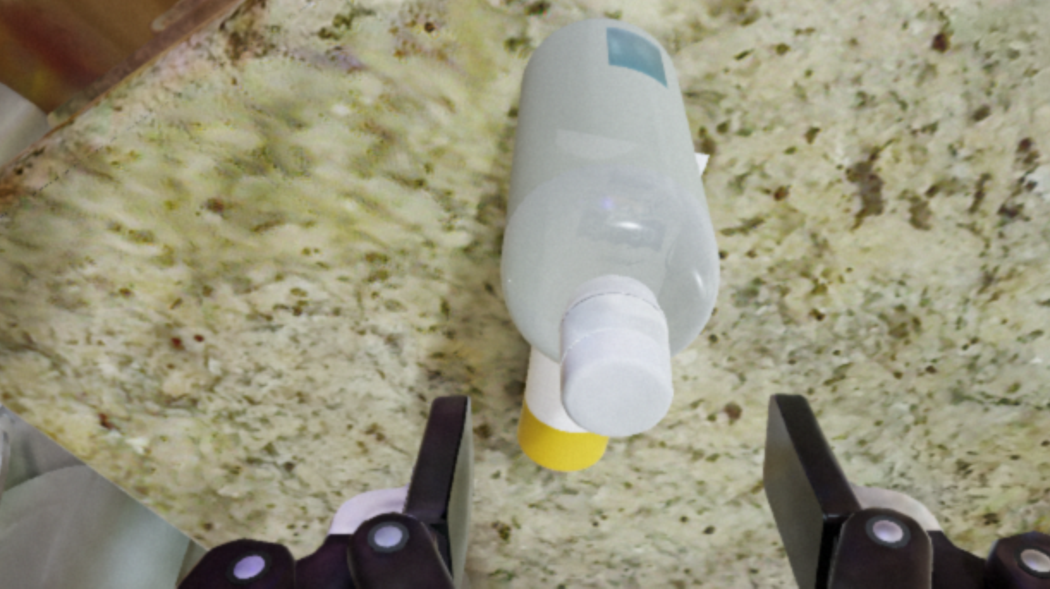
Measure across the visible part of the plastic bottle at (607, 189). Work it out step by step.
Real size ≈ 5.3 cm
Edge pixels: (508, 194), (702, 185)
Size in the image = √((702 − 508)² + (194 − 185)²) = 194 px
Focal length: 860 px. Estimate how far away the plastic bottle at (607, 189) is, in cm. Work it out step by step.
Distance from the camera = focal length × real size / size in the image = 860 × 5.3 / 194 = 23.5 cm
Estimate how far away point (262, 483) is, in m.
0.454
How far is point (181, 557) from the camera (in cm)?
108.8
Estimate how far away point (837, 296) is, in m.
0.379
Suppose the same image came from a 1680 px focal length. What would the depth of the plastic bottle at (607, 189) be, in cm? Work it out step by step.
Distance from the camera = focal length × real size / size in the image = 1680 × 5.3 / 194 = 45.9 cm
